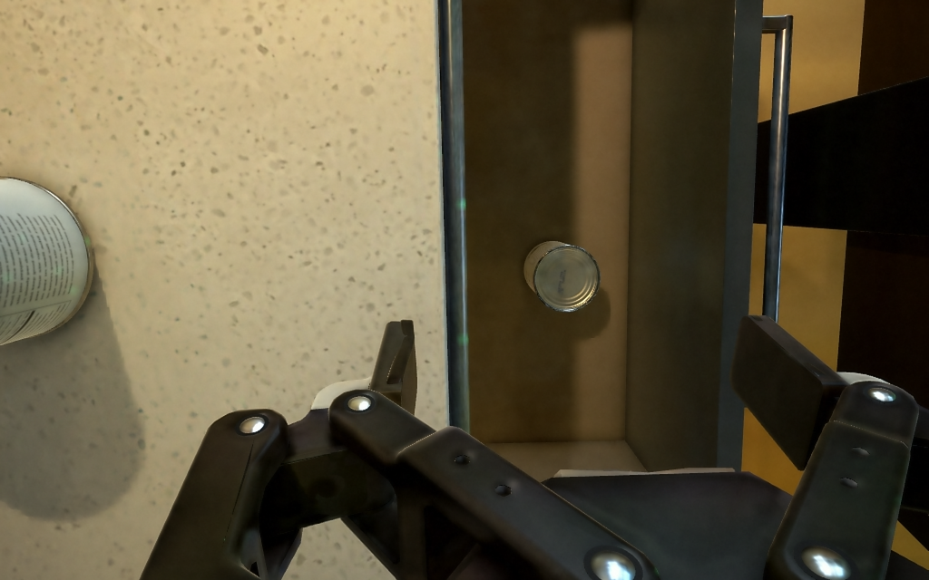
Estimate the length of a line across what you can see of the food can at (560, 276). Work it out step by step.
Actual size ≈ 7.4 cm
Edge pixels: (537, 295), (589, 253)
Size in the image = √((589 - 537)² + (295 - 253)²) = 67 px
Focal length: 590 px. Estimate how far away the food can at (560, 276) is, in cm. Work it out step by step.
Depth = focal length · actual size / size in the image = 590 · 7.4 / 67 = 65.2 cm
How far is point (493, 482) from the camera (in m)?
0.085
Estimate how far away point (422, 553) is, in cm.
9.5
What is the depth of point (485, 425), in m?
0.802
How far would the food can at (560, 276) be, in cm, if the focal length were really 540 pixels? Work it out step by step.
Depth = focal length · actual size / size in the image = 540 · 7.4 / 67 = 59.6 cm
